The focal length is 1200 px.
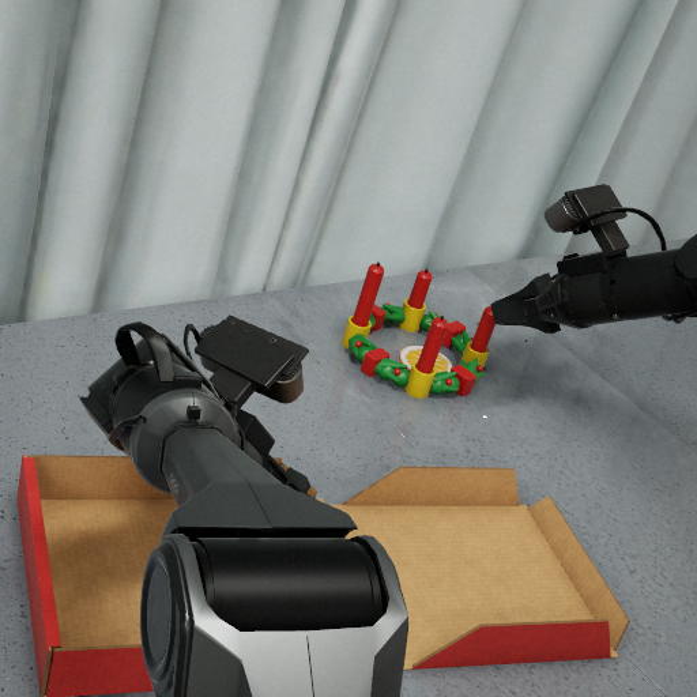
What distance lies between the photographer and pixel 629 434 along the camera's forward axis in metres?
1.203

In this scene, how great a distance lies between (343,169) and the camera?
1.324 m

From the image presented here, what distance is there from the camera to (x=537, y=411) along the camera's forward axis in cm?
119.4

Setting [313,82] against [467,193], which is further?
[467,193]

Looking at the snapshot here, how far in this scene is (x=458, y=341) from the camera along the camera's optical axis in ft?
4.048

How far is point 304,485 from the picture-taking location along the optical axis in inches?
33.25

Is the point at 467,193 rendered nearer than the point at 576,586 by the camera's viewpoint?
No

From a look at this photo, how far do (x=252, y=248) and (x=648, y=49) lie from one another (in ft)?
1.936

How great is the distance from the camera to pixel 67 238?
3.557 feet

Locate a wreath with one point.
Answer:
[470, 365]

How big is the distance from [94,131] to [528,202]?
616mm

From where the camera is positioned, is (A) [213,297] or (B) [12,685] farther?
(A) [213,297]

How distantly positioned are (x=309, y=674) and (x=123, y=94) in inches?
27.07

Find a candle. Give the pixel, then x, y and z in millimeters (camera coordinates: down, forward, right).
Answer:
(440,324), at (-22, 1118, 86)

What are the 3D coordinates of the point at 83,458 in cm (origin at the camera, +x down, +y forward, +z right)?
(8.1, 88.3, -19.5)

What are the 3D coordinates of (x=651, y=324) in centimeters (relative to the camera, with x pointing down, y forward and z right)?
(-2.8, 143.2, 36.2)

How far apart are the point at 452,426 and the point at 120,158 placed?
392mm

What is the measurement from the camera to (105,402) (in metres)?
0.688

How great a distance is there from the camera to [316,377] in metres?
1.140
